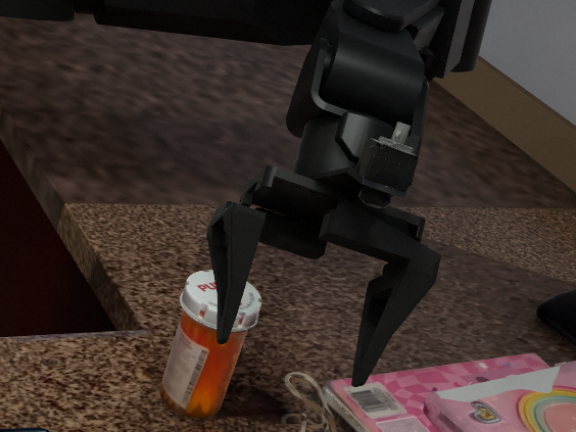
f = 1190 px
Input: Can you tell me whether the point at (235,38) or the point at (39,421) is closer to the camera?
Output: the point at (39,421)
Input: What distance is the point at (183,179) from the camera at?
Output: 1211 mm
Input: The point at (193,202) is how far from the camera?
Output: 1173 mm
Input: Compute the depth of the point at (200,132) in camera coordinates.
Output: 1327 mm
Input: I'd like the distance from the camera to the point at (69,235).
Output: 1082 mm
